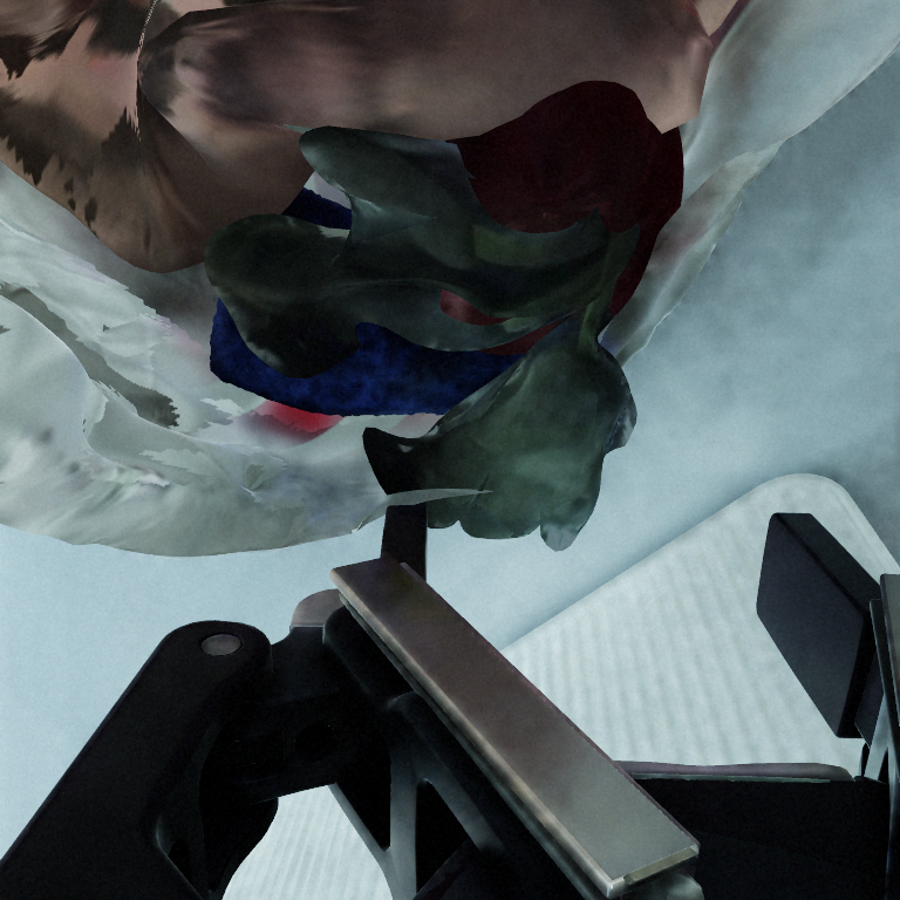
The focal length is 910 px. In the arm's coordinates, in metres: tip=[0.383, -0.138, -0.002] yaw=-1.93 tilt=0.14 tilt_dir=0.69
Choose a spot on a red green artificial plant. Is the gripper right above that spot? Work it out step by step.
Red green artificial plant: at (551, 244)
Going straight down, the gripper lands at: (578, 445)
Error right in the image ≈ -0.010 m
Error up in the image ≈ 0.051 m
Image right, in the arm's axes = (cos(yaw), sin(yaw)) = (cos(-1.93), sin(-1.93)) = (-0.352, -0.936)
Image up, in the arm's axes = (-sin(yaw), cos(yaw)) = (0.936, -0.352)
Move = error right × image right + error up × image up = -0.010 × (-0.352, -0.936) + 0.051 × (0.936, -0.352) = (0.051, -0.009) m
Target = tip + move = (0.383, -0.138) + (0.051, -0.009) = (0.434, -0.147) m
Length of the move = √(0.051² + (-0.009)²) = 0.052 m
Lined up (within 0.02 m)? 0.052 ≥ 0.02, so no
